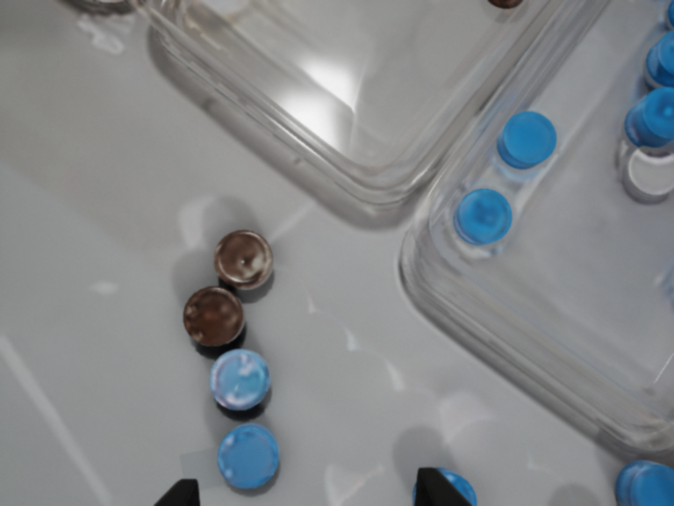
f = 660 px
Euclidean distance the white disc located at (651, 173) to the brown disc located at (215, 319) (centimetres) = 16
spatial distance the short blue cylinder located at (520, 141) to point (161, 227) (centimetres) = 13
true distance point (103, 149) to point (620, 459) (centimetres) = 21
